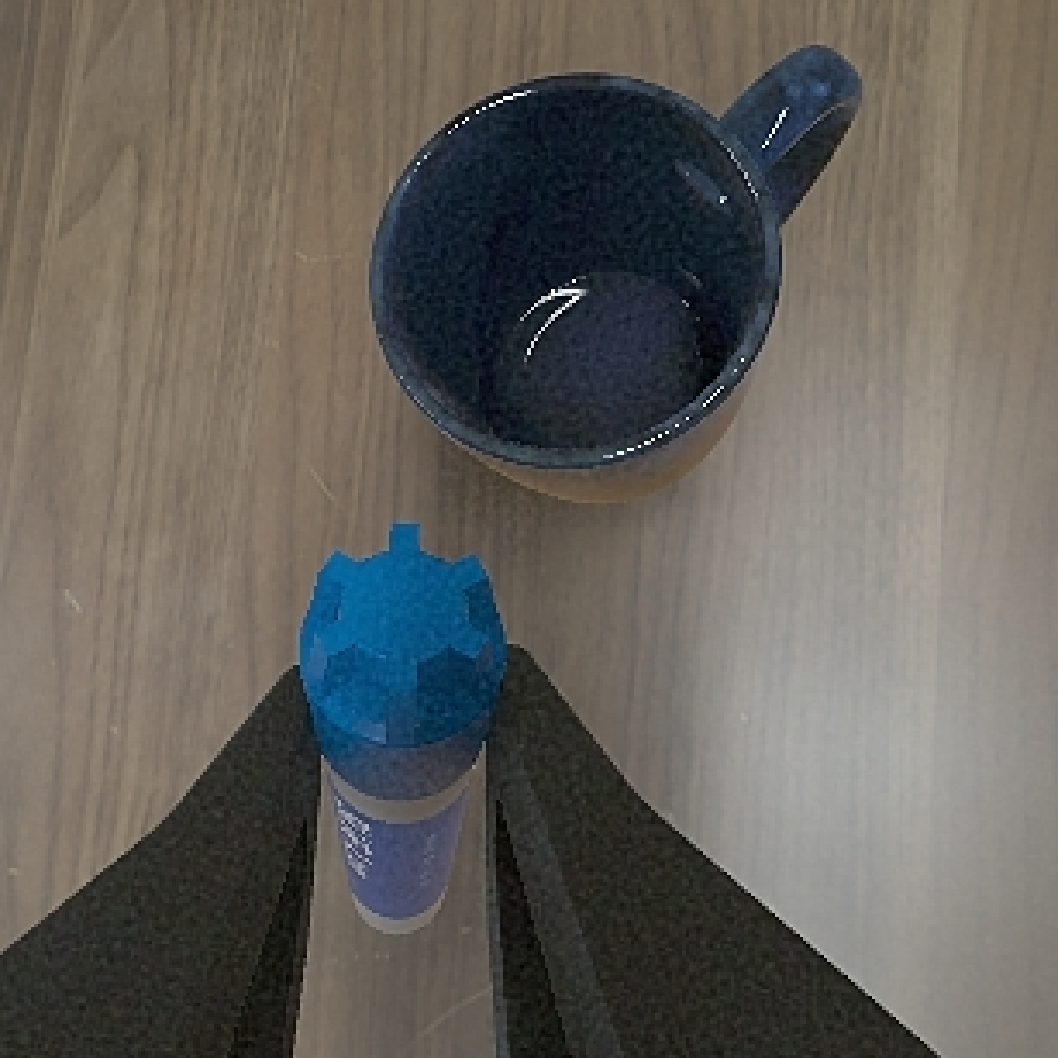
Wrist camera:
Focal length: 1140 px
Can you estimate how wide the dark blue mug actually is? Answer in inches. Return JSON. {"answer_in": 3.2}
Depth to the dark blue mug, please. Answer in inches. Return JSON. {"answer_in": 12.7}
